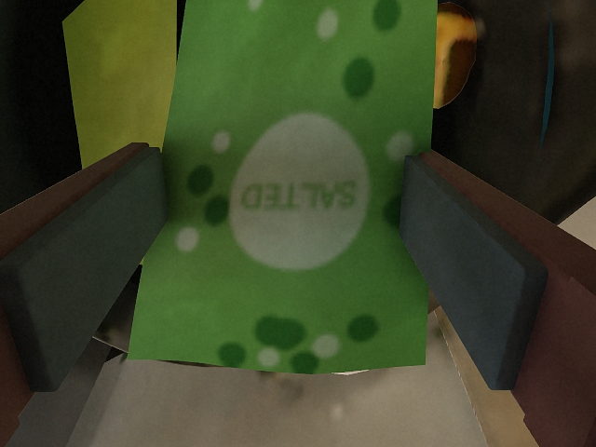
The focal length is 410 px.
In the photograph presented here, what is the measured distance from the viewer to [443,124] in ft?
0.77

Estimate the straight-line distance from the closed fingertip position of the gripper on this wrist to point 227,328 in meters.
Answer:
0.04

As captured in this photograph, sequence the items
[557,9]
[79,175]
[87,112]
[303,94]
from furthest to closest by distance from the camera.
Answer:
[87,112] > [557,9] > [303,94] > [79,175]

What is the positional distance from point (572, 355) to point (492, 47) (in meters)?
0.18

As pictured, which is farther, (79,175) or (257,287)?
(257,287)

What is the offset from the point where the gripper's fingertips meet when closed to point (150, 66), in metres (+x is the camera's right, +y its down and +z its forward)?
(-0.065, -0.062, 0.085)

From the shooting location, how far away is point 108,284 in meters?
0.07

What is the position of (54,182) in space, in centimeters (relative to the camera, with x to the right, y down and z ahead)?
(-13.2, -2.2, 22.4)

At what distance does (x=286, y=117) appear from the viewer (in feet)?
0.33

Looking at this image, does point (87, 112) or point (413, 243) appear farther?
point (87, 112)

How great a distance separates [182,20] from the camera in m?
0.21

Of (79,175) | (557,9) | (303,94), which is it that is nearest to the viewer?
(79,175)

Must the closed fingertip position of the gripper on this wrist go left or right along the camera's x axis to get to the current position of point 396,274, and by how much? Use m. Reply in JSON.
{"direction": "right", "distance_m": 0.029}

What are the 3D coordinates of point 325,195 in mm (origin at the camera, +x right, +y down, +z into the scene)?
(7, -7, 101)

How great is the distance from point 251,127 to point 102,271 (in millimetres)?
49

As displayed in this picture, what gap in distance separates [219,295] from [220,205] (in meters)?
0.02

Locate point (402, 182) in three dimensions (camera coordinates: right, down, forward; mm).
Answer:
(25, -10, 99)

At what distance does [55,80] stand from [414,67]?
19.4 centimetres

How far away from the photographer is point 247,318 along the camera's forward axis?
0.11 meters

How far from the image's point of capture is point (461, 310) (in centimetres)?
6.6

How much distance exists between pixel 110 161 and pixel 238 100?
0.03 m

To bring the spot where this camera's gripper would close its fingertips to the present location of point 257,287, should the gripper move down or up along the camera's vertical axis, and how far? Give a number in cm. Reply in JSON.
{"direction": "down", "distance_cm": 2.9}

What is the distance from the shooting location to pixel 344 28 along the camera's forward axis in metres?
0.09

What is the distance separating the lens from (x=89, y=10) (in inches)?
7.27

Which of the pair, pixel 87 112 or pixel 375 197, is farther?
pixel 87 112

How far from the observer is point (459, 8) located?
18.9 cm
